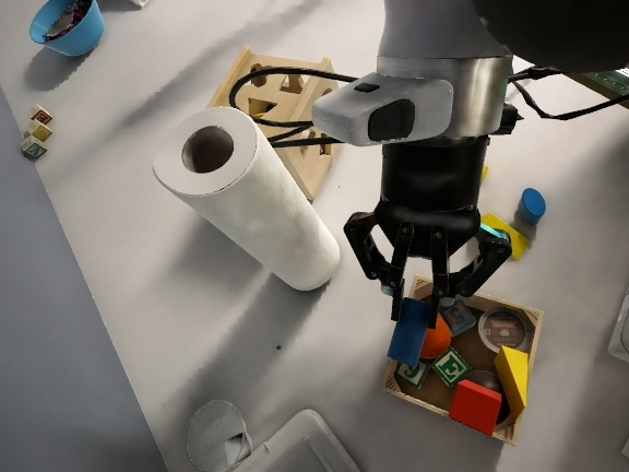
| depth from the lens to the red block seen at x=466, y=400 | 14.3in |
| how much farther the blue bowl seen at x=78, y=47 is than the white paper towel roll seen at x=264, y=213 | 21.5in |
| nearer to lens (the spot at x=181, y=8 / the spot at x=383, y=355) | the spot at x=383, y=355 |
